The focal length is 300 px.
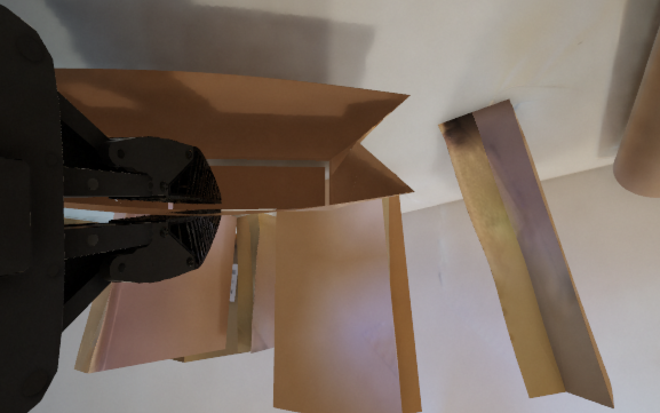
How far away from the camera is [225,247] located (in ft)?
2.01

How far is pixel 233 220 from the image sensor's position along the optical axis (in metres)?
0.64

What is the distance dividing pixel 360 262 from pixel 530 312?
198mm

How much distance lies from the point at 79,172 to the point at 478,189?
32.2cm

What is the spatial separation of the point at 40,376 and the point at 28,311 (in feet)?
0.05

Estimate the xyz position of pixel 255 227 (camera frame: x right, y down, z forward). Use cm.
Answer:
(-15.6, 4.3, 62.4)

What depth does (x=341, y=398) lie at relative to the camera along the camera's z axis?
38.5 centimetres

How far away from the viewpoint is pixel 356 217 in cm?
43.2

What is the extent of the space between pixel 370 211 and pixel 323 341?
0.638 ft

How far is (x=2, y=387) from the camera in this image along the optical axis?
2.14 inches

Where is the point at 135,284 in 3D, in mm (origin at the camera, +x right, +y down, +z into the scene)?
(-303, 121, 463)

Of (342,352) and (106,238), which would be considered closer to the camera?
(106,238)

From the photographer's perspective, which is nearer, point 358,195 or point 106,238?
point 106,238

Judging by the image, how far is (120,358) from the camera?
43.2 centimetres

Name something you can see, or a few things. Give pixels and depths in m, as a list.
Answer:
- standing brown paper bag (508, 220): 0.299 m

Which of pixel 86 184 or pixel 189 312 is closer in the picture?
pixel 86 184

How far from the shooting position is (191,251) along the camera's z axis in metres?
0.14

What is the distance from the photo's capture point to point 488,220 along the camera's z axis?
11.93 inches
